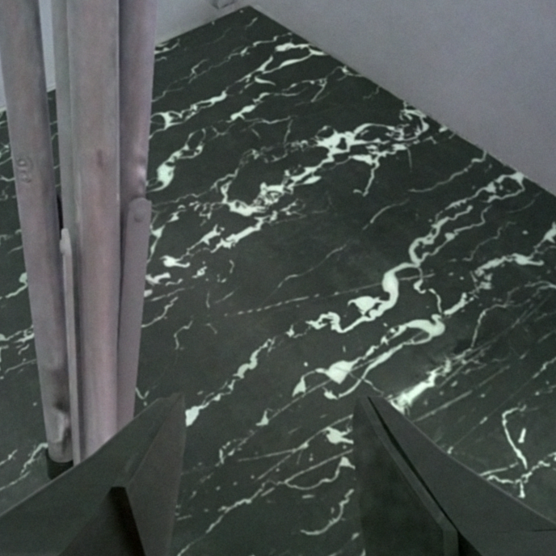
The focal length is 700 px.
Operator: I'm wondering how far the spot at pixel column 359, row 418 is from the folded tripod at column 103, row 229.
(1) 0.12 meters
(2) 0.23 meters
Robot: 1
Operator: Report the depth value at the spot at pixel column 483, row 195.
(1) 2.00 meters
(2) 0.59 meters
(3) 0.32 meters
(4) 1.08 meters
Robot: 2
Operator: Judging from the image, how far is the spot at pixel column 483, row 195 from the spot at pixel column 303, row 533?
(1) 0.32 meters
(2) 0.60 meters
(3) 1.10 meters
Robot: 1
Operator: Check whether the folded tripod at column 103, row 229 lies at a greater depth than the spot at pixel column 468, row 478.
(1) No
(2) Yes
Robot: 2
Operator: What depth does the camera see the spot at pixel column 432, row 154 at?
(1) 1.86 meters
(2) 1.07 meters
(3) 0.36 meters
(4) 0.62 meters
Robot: 4
